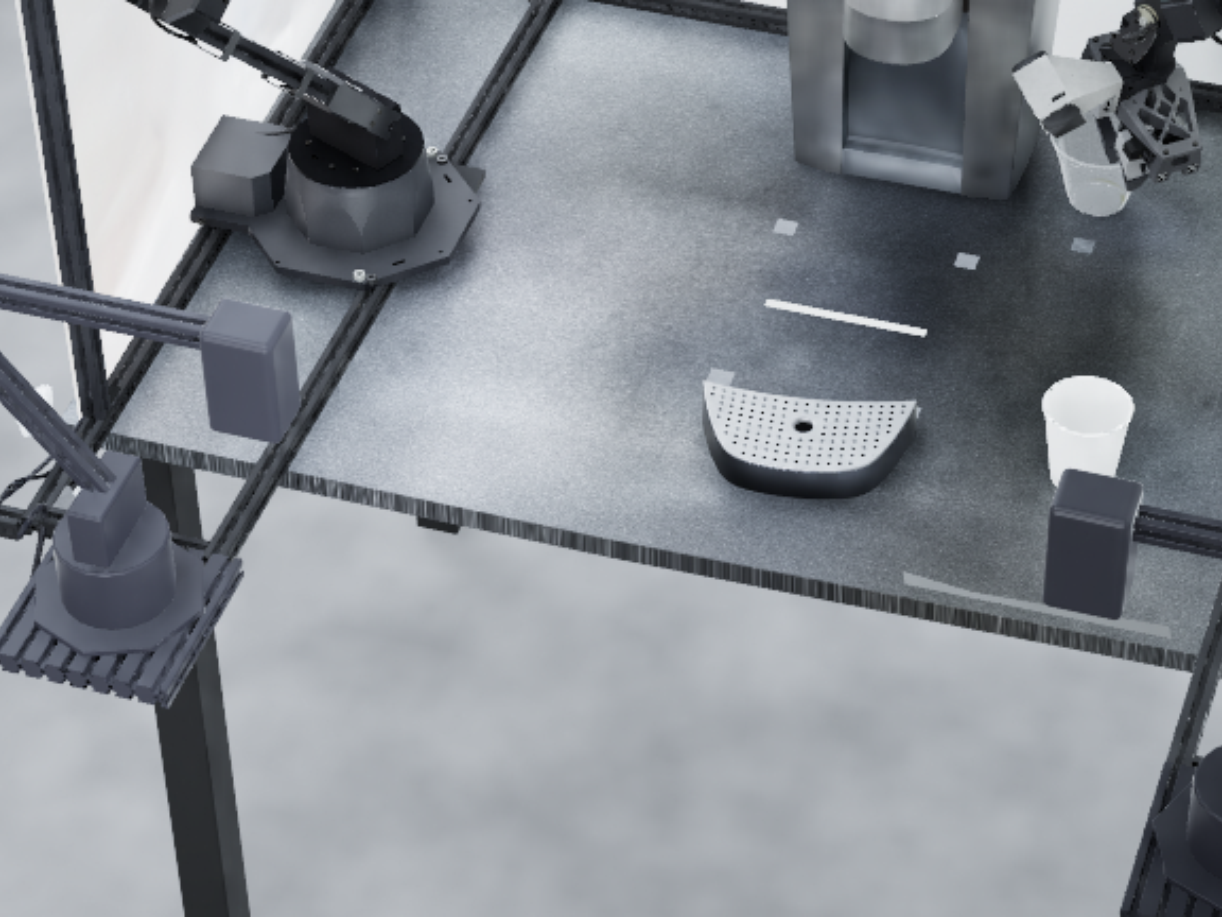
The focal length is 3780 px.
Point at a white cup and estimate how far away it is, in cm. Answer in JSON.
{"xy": [1089, 419], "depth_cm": 323.7}
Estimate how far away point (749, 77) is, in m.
3.669
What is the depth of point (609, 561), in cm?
423.8
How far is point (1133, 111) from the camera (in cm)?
333.6
